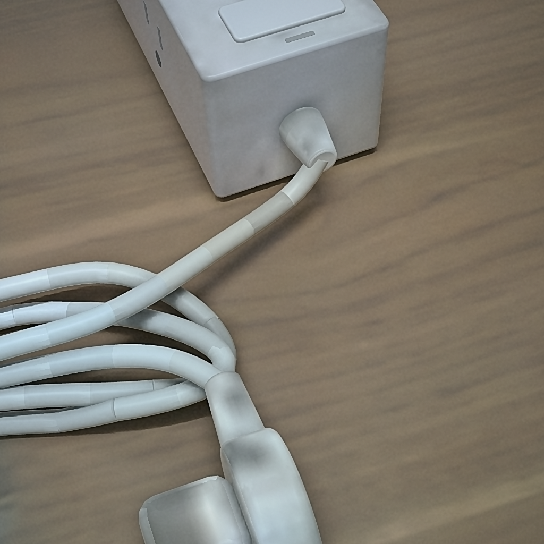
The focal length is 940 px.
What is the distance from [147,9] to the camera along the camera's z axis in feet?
0.894

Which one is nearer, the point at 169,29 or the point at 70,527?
the point at 70,527

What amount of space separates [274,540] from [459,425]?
0.068 meters

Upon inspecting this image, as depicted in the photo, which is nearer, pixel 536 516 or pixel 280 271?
pixel 536 516

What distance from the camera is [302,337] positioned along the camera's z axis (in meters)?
0.244

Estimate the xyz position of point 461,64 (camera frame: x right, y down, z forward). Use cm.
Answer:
(6.1, -6.7, 30.3)

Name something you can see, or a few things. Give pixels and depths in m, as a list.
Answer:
- white power cord (261, 455): 0.187 m

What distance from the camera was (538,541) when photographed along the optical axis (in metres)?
0.211

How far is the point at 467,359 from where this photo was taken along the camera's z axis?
0.239m

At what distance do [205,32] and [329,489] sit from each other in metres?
0.118

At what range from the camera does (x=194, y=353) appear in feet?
0.793

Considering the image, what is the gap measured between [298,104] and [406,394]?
3.22 inches

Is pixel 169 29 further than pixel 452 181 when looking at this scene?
No

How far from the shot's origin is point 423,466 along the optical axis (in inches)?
8.73

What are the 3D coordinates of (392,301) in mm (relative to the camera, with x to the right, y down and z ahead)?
(32, 8, 249)

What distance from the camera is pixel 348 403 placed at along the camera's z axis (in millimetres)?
232

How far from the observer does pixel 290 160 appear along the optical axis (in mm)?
268

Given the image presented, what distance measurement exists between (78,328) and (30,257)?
5.1 centimetres
